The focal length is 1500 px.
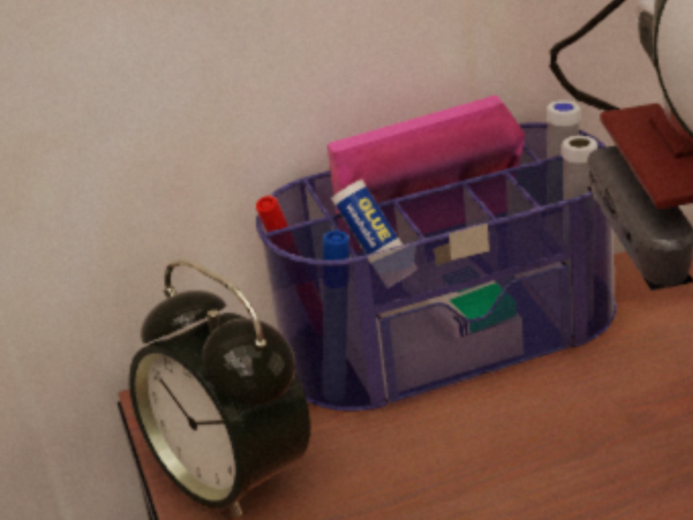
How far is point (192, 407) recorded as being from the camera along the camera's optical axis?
811 mm

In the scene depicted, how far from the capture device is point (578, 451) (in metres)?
0.84

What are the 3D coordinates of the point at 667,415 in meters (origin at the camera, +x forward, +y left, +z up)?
(0.856, -0.185, -0.090)

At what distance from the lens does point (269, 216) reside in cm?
85.9

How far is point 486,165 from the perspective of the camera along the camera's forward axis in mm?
905

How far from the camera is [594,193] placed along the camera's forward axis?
2.212 ft

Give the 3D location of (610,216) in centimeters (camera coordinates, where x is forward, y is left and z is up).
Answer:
(65.3, -11.6, 1.9)

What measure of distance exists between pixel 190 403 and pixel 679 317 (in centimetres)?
31.9

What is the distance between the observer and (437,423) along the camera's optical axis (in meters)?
0.87

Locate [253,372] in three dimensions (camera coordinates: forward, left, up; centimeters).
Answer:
(77.0, 4.7, -5.7)

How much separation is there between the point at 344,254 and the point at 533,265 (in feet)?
0.39

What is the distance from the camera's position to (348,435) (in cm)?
87.5

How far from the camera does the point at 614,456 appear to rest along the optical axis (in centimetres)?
83.2

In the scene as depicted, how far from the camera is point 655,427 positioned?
84.8 cm
